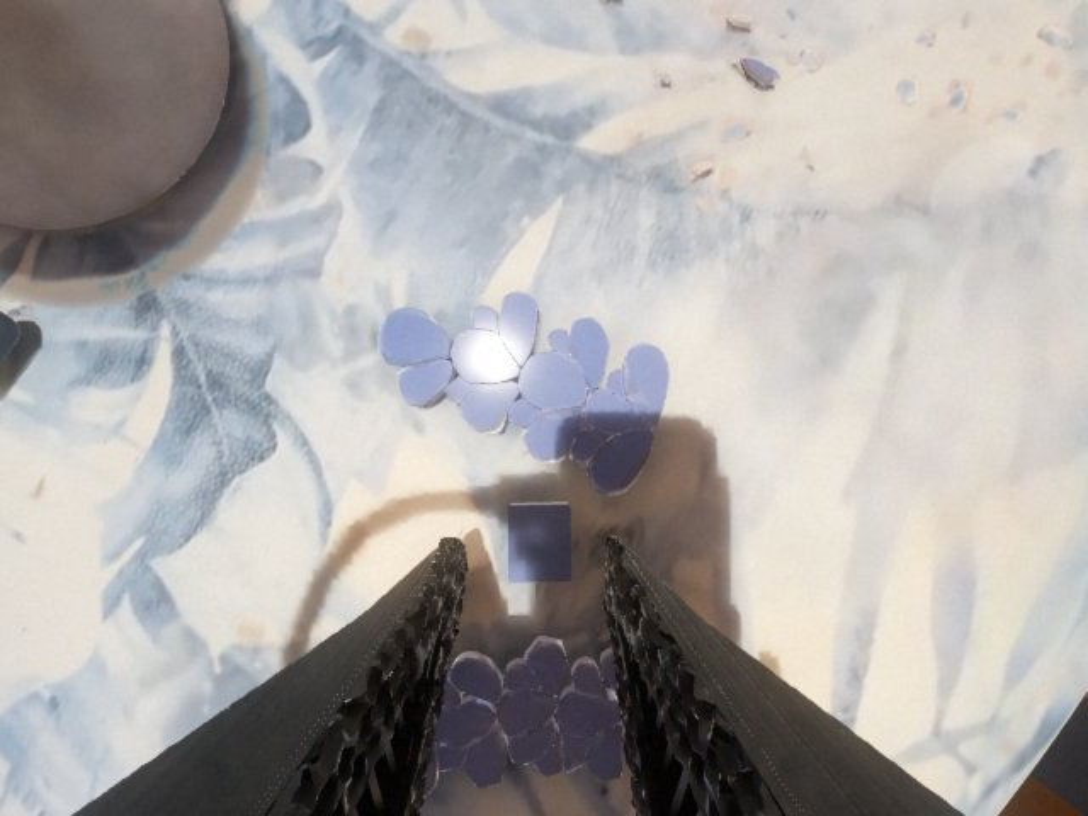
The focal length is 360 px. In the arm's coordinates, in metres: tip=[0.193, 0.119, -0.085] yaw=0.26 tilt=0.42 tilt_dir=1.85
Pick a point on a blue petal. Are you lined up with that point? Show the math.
Blue petal: pixel (633, 453)
Spot straight below the gripper: (534, 548)
Gap right in the image ≈ 0.027 m
Gap up in the image ≈ 0.028 m
Image right, in the arm's axes = (cos(yaw), sin(yaw)) = (cos(0.26), sin(0.26)) = (0.966, 0.257)
Image up, in the arm's axes = (-sin(yaw), cos(yaw)) = (-0.257, 0.966)
Move = gap right × image right + gap up × image up = 0.027 × (0.966, 0.257) + 0.028 × (-0.257, 0.966) = (0.019, 0.034) m
Target = tip + move = (0.193, 0.119) + (0.019, 0.034) = (0.212, 0.153) m
Length of the move = √(0.019² + 0.034²) = 0.039 m
Lined up (within 0.02 m)? 0.039 ≥ 0.02, so no
